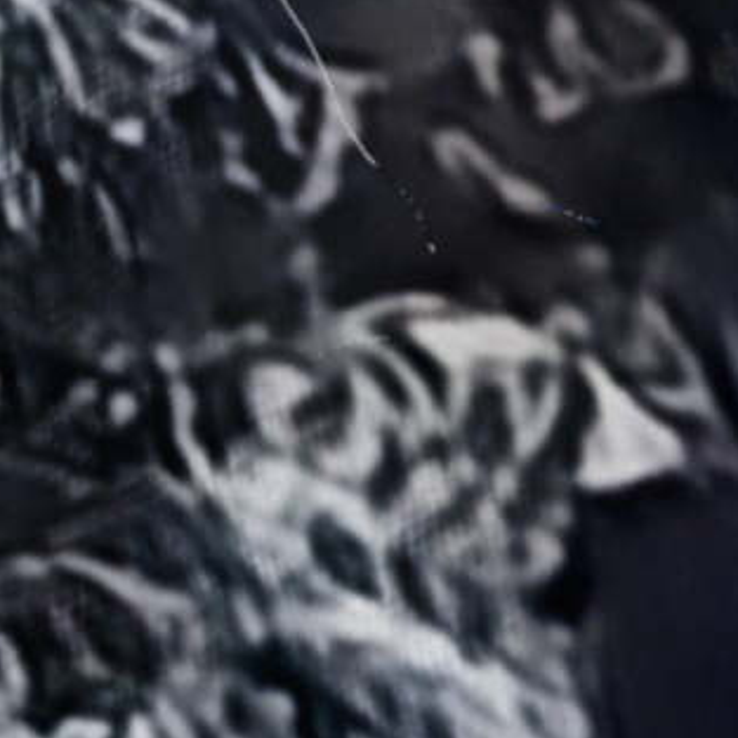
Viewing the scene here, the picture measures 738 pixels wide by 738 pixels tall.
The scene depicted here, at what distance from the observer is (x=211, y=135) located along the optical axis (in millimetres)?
208

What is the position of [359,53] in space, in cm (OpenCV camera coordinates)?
(-0.1, -3.9, 20.5)

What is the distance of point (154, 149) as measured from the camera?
0.208m

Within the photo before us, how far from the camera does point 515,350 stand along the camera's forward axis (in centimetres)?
20.4

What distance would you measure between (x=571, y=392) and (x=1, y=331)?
0.073m

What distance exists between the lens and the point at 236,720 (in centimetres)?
20.8

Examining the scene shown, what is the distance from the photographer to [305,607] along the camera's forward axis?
0.205 meters

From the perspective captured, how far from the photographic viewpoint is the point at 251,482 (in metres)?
0.205

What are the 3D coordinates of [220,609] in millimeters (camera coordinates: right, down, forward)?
(-18, 30, 208)

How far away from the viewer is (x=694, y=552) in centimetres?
19.9

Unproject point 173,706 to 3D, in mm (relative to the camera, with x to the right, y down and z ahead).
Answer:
(-24, 42, 208)

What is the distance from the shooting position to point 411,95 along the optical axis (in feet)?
0.671

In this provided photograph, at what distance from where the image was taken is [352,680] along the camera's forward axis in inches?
8.02
